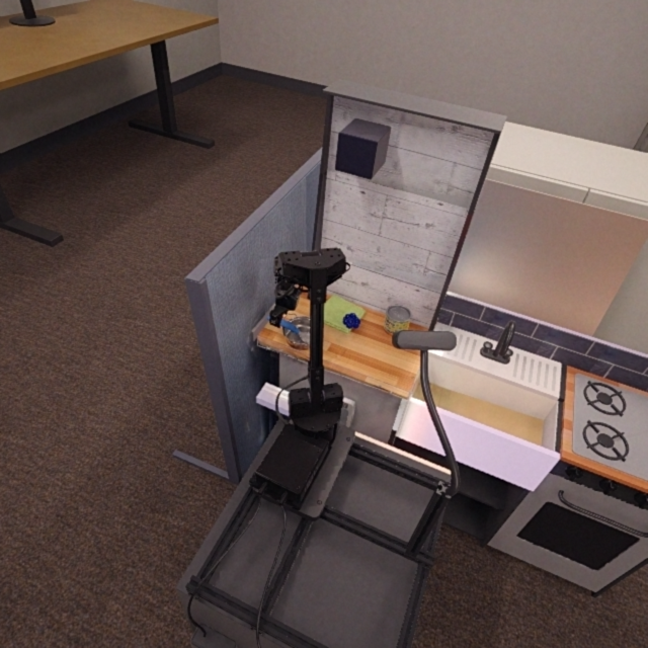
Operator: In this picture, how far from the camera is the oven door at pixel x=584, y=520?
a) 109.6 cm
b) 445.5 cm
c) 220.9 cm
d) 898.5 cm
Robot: a
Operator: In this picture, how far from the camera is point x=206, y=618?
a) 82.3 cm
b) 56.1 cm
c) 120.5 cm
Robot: a
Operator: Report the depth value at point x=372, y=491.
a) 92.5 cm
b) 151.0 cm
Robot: a
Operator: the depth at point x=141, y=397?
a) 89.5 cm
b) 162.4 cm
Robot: b
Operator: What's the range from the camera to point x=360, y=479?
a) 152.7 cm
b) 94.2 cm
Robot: b
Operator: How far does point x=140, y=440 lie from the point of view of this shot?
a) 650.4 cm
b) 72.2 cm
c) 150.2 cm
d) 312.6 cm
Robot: c
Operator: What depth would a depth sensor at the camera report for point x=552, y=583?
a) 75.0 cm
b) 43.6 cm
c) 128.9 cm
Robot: c
